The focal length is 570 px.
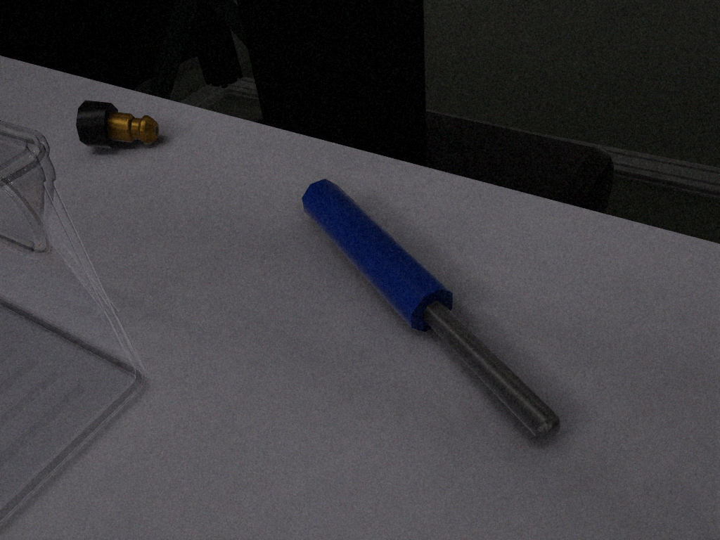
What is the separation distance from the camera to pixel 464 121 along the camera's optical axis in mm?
898

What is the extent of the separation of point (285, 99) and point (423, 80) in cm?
17.9

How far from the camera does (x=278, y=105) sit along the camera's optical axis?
0.67m

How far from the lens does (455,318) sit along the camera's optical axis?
0.15 m

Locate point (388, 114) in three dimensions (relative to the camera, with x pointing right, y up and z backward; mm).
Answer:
(34, 184, -674)

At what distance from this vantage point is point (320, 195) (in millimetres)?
194

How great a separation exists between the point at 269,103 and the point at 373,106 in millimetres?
130

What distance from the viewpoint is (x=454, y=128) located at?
884mm

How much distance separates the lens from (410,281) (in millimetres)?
157

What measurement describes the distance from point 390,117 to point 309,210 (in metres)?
0.51

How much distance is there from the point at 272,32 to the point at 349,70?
9.8 centimetres

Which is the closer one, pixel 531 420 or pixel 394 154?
pixel 531 420

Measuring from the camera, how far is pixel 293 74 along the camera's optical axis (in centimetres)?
62.9

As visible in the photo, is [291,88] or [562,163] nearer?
[291,88]

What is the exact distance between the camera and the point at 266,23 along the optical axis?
60.9 centimetres

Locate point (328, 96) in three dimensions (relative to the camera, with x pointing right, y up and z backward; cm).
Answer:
(-3.5, 18.8, -61.8)

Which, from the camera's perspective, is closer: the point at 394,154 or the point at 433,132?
the point at 394,154
